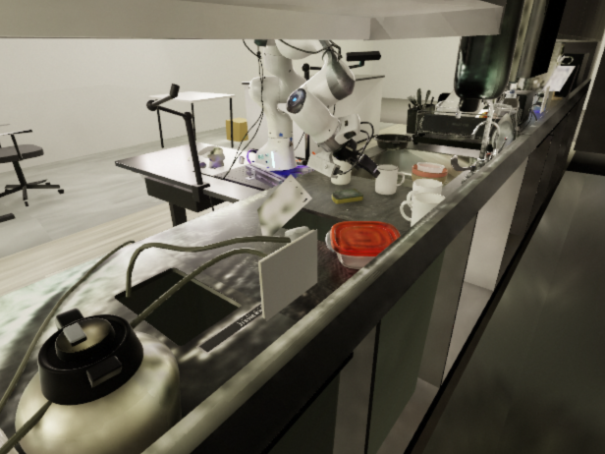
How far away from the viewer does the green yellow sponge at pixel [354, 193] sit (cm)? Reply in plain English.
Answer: The estimated depth of the green yellow sponge at pixel [354, 193] from the camera is 118.4 cm.
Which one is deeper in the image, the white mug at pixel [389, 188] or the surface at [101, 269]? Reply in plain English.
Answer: Of the surface at [101, 269] and the white mug at pixel [389, 188], the more remote from the camera is the white mug at pixel [389, 188].
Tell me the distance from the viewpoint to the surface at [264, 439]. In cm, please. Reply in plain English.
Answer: By my estimate, the surface at [264, 439] is 43.9 cm from the camera.
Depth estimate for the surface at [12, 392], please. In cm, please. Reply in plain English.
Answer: From the viewpoint of this photo, the surface at [12, 392] is 52.1 cm away.
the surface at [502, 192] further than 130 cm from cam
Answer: yes
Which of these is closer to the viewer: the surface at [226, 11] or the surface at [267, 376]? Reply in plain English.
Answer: Between the surface at [226, 11] and the surface at [267, 376], the one closer to the camera is the surface at [267, 376].
